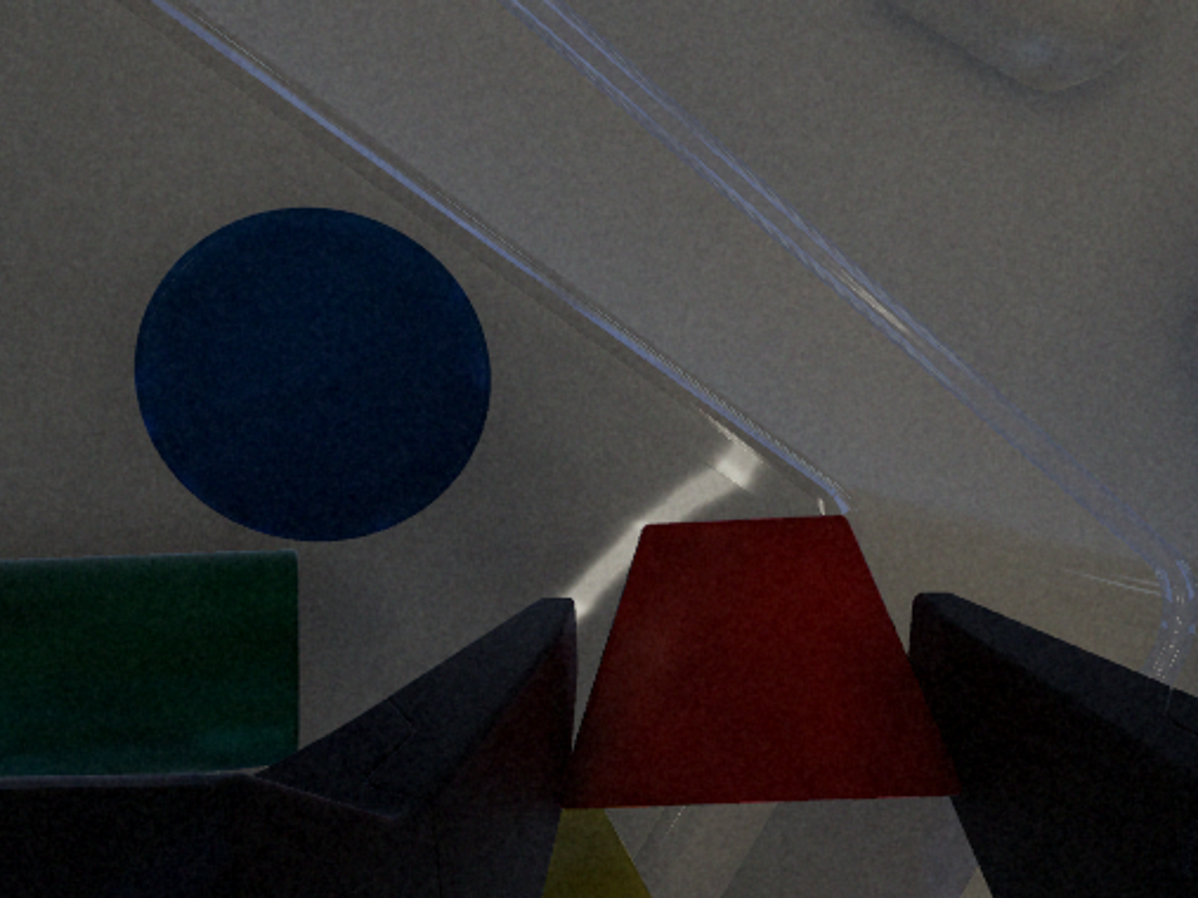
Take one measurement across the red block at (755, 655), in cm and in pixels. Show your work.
True size ≈ 3.0 cm
Edges: (751, 519), (761, 803)
Apparent size = √((761 - 751)² + (803 - 519)²) = 284 px
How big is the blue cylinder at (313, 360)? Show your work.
True size ≈ 2.9 cm
Edges: (313, 207), (313, 541)
Apparent size = 541 - 207 = 334 px
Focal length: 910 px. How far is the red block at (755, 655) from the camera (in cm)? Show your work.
Distance from the camera = focal length · true size / apparent size = 910 · 3.0 / 284 = 9.6 cm
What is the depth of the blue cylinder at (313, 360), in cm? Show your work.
Distance from the camera = focal length · true size / apparent size = 910 · 2.9 / 334 = 7.9 cm
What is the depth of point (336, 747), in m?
0.067
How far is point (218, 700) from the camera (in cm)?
11.0
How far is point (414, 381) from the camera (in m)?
0.081
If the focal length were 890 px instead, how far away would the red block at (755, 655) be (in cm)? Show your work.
Distance from the camera = focal length · true size / apparent size = 890 · 3.0 / 284 = 9.4 cm
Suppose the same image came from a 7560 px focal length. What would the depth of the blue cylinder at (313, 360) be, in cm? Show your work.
Distance from the camera = focal length · true size / apparent size = 7560 · 2.9 / 334 = 65.6 cm
